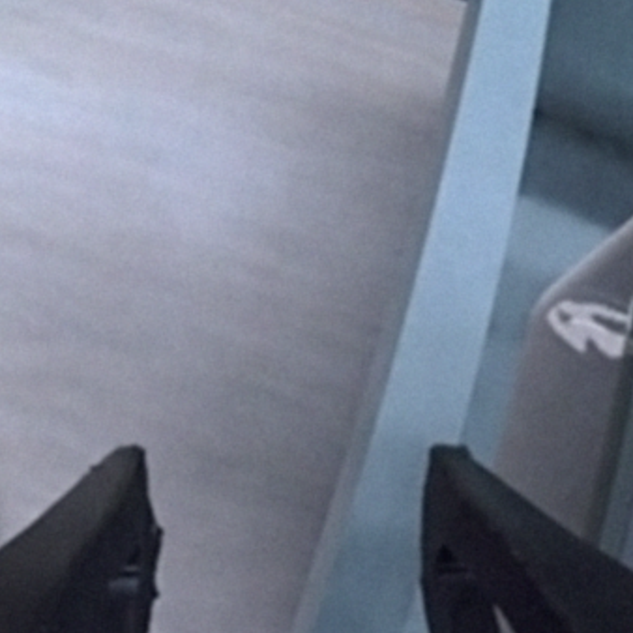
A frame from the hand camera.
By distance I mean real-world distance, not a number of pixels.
what is distance between point (21, 107) and point (399, 220)
=> 17.9 cm
what is distance between point (27, 523) and point (15, 176)
=> 14.9 cm
what is distance between point (446, 553) and point (0, 278)
=> 25.6 cm
